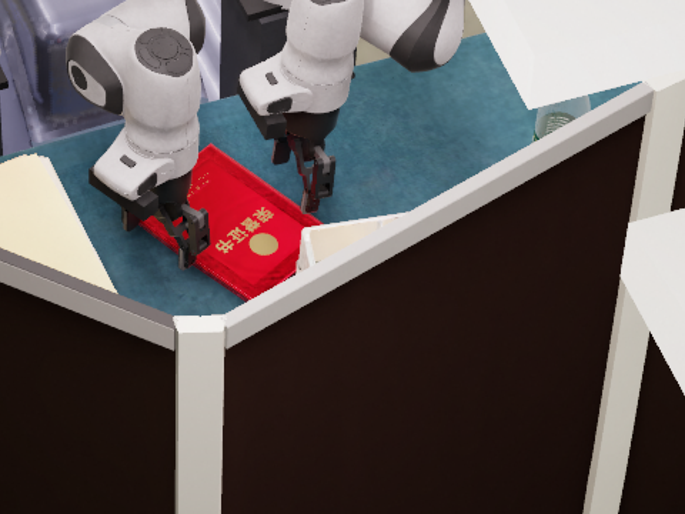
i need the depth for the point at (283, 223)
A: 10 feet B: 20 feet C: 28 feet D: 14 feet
D
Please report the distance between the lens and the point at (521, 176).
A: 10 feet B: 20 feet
A
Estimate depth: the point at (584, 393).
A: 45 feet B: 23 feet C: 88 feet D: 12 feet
D
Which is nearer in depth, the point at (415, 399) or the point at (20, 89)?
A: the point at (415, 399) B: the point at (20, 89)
A
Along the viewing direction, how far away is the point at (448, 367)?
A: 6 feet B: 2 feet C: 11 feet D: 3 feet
C
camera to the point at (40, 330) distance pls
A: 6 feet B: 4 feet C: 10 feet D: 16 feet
C
